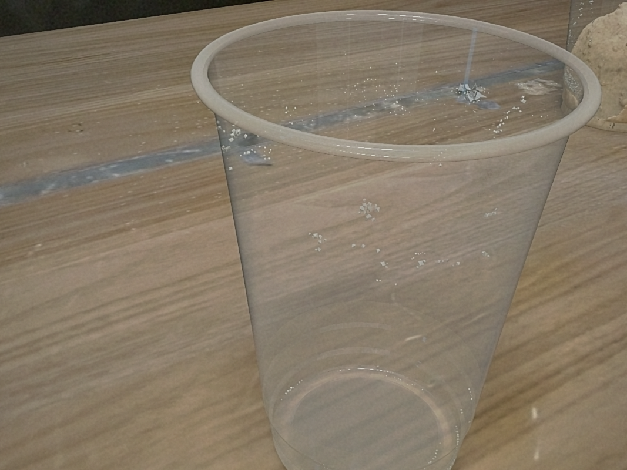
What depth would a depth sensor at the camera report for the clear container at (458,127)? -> Depth: 216 millimeters.
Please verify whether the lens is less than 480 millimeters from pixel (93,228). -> yes
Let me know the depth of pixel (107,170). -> It's 393 millimeters away.
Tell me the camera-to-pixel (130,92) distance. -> Roughly 488 millimeters from the viewpoint.
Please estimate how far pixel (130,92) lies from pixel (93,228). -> Roughly 173 millimeters in a straight line.
